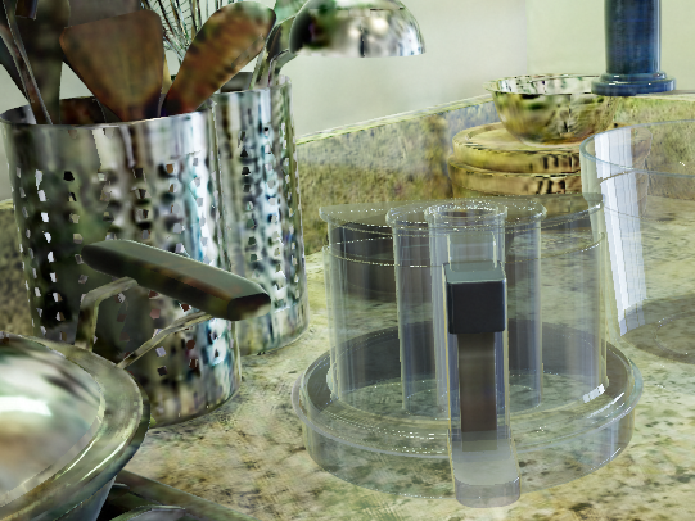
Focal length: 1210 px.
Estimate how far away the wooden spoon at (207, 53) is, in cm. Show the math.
True span ≈ 3.3 cm
Opposite edges: (193, 37), (231, 79)
Apparent span = √((231 − 193)² + (79 − 37)²) = 57 px
Depth = focal length × true span / apparent span = 1210 × 3.3 / 57 = 70.1 cm
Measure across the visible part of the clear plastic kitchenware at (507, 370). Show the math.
True span ≈ 19.3 cm
Opposite edges: (294, 382), (635, 364)
Apparent span = √((635 − 294)² + (382 − 364)²) = 341 px
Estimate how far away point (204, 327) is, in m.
0.71
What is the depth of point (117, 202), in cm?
66.2
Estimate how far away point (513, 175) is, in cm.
109.0
